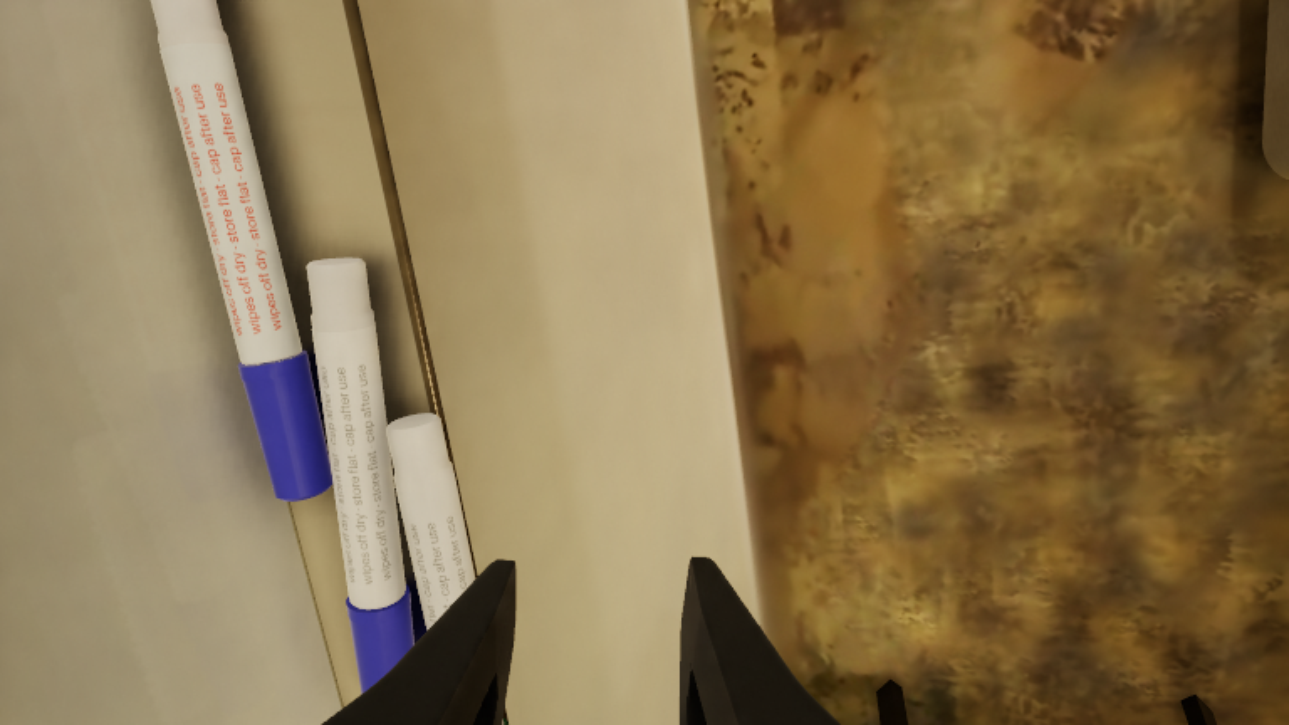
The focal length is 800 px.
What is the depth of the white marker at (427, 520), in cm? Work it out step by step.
True span ≈ 1.5 cm
Edges: (404, 526), (461, 513)
Span in the image = √((461 − 404)² + (526 − 513)²) = 58 px
Distance = focal length × true span ÷ span in the image = 800 × 1.5 ÷ 58 = 20.7 cm
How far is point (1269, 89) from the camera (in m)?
0.765
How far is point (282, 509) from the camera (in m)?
0.242
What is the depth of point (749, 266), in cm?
100.8
